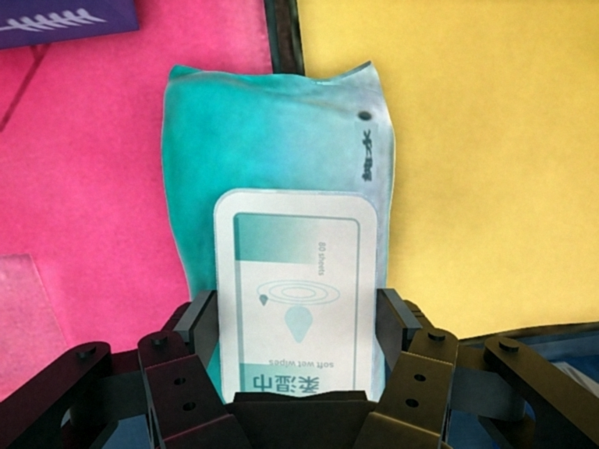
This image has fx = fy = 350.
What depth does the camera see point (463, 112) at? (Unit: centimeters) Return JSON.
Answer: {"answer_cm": 17}
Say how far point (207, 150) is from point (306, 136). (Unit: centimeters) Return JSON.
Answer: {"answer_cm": 4}
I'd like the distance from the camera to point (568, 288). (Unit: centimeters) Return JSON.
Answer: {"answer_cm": 19}
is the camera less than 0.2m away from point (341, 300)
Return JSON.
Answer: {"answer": true}
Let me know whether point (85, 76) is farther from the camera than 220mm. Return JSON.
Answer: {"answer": false}
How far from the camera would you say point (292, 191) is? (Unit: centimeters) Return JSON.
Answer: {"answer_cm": 14}
